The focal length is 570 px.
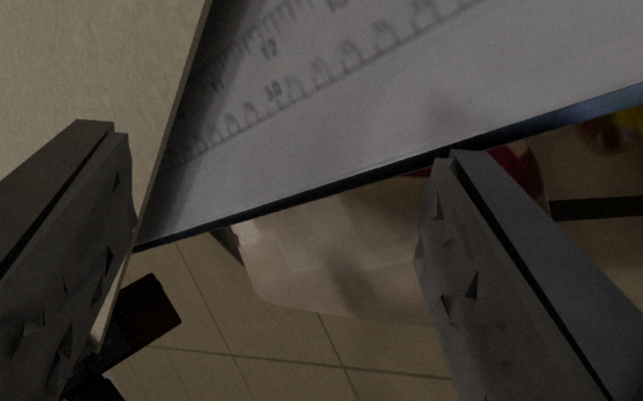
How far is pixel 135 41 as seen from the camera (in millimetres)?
148

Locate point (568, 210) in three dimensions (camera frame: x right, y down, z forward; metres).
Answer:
(0.303, 0.013, 0.732)

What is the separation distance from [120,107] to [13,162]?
0.14m

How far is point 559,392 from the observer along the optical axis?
3.7 centimetres

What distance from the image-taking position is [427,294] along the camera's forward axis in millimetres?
65

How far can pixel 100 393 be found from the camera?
351 millimetres

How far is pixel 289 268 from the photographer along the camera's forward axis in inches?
29.22

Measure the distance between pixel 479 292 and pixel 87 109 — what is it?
16.6cm

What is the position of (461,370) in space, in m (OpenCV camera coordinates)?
(0.013, 0.016, 0.053)

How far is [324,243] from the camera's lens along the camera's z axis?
670mm

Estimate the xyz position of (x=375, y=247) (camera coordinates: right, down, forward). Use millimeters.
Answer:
(56, 51, 613)

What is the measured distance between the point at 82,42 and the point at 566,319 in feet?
0.54

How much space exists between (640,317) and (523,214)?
0.59 inches

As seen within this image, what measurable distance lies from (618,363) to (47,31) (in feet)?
0.63

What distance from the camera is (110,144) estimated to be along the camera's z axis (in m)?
0.06

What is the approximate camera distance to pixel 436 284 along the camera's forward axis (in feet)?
0.20

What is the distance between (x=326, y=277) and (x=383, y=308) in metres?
0.09

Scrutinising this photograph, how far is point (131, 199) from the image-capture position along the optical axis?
0.07 meters
